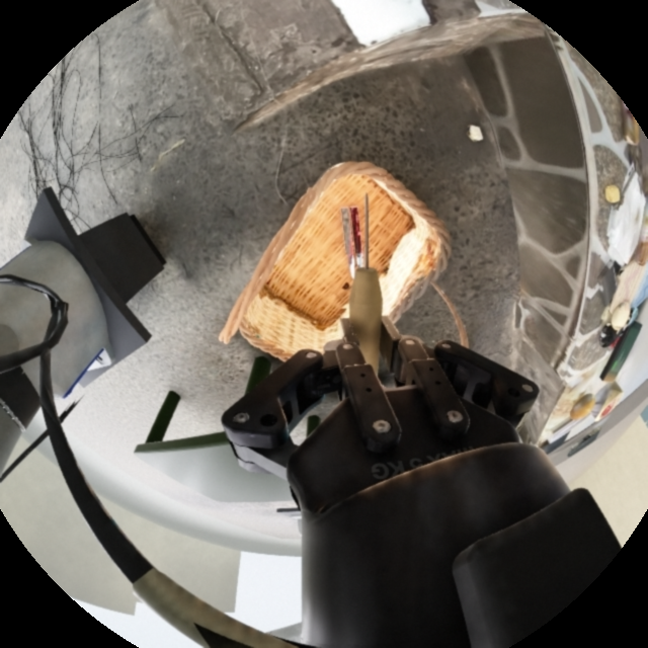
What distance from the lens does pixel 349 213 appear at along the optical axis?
310 millimetres

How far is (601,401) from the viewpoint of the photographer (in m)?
0.307

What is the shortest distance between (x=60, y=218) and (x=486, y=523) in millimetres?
319

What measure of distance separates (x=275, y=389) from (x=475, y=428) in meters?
0.075

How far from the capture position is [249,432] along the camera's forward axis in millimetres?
76

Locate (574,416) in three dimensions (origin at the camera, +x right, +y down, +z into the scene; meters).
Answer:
(0.506, 0.187, 0.317)

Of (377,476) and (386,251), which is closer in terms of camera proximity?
(377,476)

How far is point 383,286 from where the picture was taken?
32.3 cm

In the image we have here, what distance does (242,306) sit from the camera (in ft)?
0.449

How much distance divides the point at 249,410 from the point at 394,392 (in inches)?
2.17

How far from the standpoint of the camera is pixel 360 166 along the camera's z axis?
7.13 inches

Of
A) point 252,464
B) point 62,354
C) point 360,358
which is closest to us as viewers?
point 252,464

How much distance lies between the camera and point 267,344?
29.5 centimetres

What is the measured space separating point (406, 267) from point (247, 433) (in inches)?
10.66

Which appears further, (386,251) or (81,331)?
(386,251)

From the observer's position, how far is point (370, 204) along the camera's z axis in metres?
0.302

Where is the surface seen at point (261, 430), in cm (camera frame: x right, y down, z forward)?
(-2.0, 3.4, 7.7)
